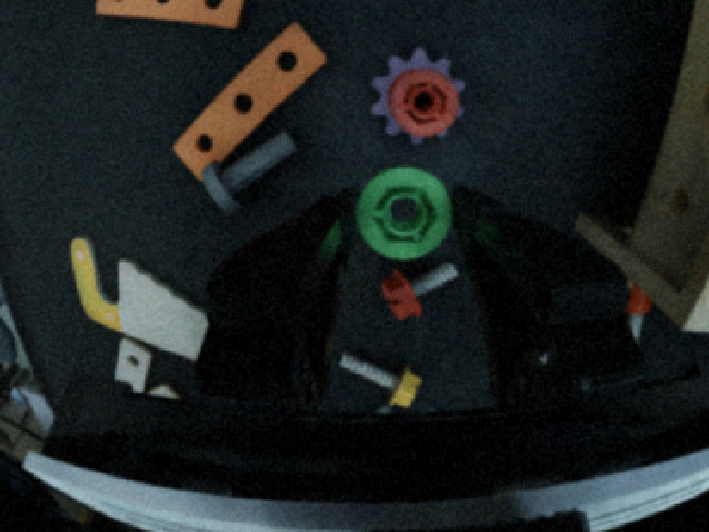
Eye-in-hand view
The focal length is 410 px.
Next, the distance between the orange strip @ column 277, row 86 and the saw @ column 164, row 312. Answer in centimetres. Answer in a sentence. A string stretched from the orange strip @ column 277, row 86 to the saw @ column 164, row 312 would measure 18.8 centimeters.
Next, the distance between the red nut @ column 448, row 109 and the surface at column 405, row 12. Answer in centimetres. Answer in a sentence. A string stretched from the red nut @ column 448, row 109 to the surface at column 405, row 12 would measure 6.8 centimeters.
Next, the distance between the green nut @ column 437, row 214 and the surface at column 162, row 264. Answer in centimetres. Answer in a sentence. A string stretched from the green nut @ column 437, row 214 to the surface at column 162, row 264 would measure 22.2 centimeters.
Next, the distance between the surface at column 592, row 250 and the grey fastener @ column 221, row 178. Answer in centimetres. Answer in a sentence. A string stretched from the surface at column 592, row 250 to the grey fastener @ column 221, row 178 would measure 20.1 centimeters.
Next, the distance between the surface at column 680, row 340 and the surface at column 425, row 240. Answer in centimetres. Answer in a sentence. A string stretched from the surface at column 680, row 340 to the surface at column 425, row 240 would measure 32.1 centimeters.
Next, the distance between the surface at column 272, row 16 and the surface at column 651, row 393. Answer in centimetres. Answer in a sentence. A string stretched from the surface at column 272, row 16 to the surface at column 651, row 393 would measure 24.5 centimeters.
